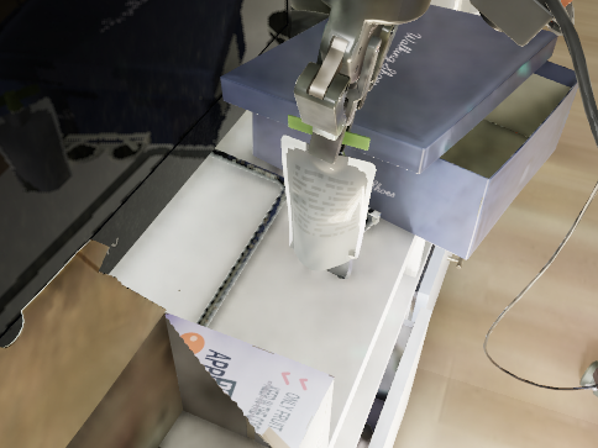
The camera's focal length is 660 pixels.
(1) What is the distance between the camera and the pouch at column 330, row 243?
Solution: 53.7 centimetres
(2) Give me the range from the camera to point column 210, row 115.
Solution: 77.6 centimetres
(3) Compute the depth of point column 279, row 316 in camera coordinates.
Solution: 66.5 centimetres
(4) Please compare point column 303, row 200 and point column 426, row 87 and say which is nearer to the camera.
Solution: point column 303, row 200
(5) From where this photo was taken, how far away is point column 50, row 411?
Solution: 37.7 centimetres
